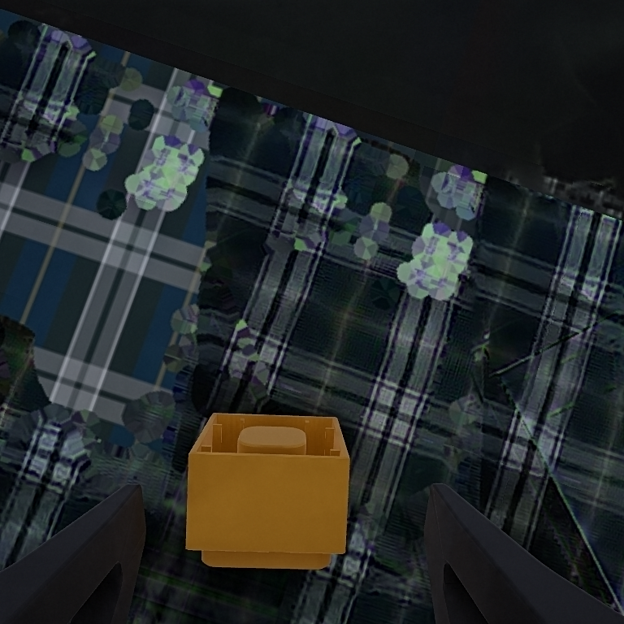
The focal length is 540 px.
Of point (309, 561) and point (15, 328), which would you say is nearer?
point (309, 561)

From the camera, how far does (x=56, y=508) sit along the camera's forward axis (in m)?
0.134

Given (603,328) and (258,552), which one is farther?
(603,328)

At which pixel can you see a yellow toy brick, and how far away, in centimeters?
(264,463), 10.3 centimeters

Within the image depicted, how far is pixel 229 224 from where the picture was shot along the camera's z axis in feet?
0.472

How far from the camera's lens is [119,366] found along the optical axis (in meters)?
0.139

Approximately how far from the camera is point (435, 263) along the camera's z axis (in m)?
0.145

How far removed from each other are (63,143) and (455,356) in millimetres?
119

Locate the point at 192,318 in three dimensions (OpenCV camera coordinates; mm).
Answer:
(-31, 2, 141)

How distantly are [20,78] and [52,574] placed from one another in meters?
0.131

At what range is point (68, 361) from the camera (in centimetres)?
13.8

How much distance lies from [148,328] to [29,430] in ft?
0.127

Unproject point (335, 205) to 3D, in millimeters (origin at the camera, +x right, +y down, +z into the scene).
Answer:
(6, -29, 145)

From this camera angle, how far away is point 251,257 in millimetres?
143

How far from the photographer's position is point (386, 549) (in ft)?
0.447

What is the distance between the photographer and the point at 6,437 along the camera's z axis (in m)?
0.136

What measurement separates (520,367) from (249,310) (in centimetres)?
7.3
